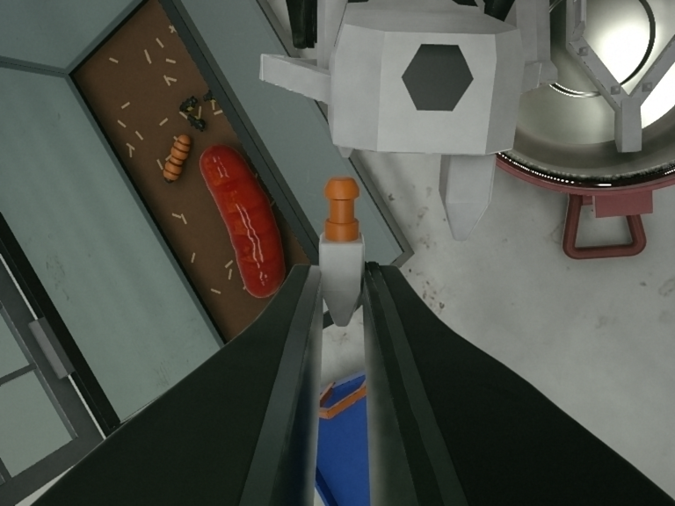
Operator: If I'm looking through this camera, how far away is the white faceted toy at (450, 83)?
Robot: 0.080 m.
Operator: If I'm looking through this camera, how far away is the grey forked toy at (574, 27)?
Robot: 0.218 m.
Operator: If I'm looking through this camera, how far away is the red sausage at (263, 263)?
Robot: 0.294 m.
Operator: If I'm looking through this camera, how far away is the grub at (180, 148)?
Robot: 0.316 m.
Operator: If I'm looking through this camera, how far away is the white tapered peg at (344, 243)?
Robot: 0.099 m.
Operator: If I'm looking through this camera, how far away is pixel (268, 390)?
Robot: 0.062 m.
